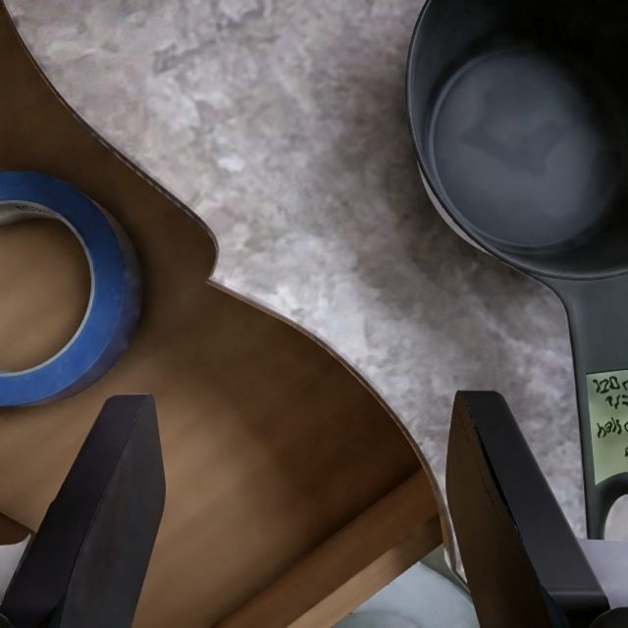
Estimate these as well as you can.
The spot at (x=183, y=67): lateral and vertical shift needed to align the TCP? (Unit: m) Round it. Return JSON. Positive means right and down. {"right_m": -0.04, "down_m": -0.04}
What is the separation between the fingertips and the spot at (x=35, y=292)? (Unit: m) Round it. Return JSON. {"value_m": 0.25}
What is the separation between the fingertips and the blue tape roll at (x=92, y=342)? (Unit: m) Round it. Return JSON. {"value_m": 0.21}
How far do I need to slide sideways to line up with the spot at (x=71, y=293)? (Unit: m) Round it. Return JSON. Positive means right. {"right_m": -0.12}
